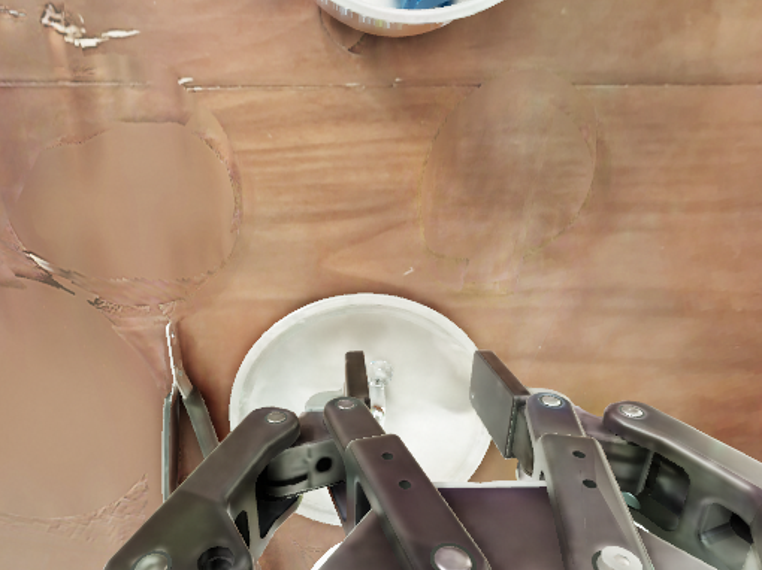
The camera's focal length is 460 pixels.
- How far apart are the fingertips and point <387, 366>?
- 0.141 m
